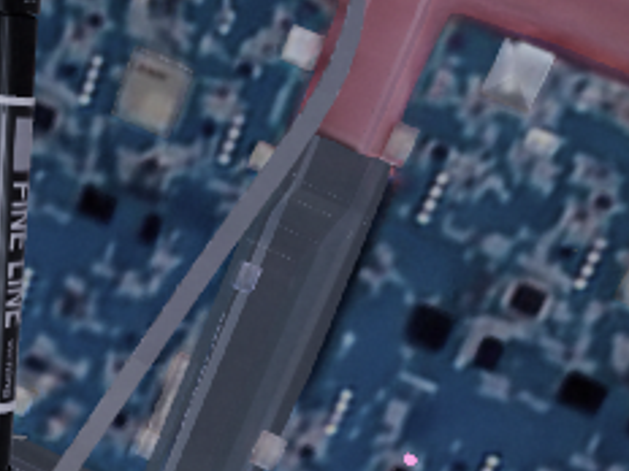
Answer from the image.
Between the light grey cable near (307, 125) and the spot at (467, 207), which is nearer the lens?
the light grey cable near (307, 125)

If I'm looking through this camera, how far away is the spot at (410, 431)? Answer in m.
about 0.316 meters

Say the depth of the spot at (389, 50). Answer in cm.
about 29.3 centimeters

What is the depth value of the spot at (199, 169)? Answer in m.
about 0.317 meters

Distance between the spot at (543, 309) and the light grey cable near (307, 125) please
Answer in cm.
about 8.4 centimeters

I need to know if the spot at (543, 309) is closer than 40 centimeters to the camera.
yes

